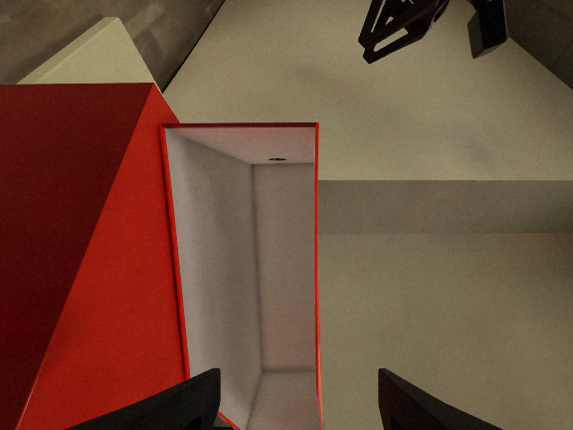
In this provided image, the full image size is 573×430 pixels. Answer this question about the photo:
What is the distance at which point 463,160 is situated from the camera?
105.5 cm

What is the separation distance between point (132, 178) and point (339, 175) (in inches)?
38.66

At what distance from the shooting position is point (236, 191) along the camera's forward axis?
0.338m

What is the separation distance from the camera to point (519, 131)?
1.139 meters

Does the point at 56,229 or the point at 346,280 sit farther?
the point at 346,280

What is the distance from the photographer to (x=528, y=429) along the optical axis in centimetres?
83.6

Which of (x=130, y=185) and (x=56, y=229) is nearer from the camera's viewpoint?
(x=56, y=229)

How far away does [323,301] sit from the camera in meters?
1.233

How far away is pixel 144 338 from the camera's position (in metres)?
0.167

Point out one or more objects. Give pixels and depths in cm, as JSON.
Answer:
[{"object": "red file box", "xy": [226, 285], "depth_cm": 29.3}]

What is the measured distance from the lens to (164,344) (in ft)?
0.611

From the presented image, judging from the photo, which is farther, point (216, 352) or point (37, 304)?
point (216, 352)

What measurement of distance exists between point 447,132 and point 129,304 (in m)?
1.502

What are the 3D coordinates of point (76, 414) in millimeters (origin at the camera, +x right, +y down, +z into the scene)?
(-95, 92, 123)

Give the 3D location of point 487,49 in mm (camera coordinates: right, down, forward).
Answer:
(220, -180, 228)

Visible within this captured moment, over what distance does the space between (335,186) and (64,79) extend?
0.949 metres

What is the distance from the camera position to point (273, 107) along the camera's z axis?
1433 mm

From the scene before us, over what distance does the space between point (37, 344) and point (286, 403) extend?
38.5 cm
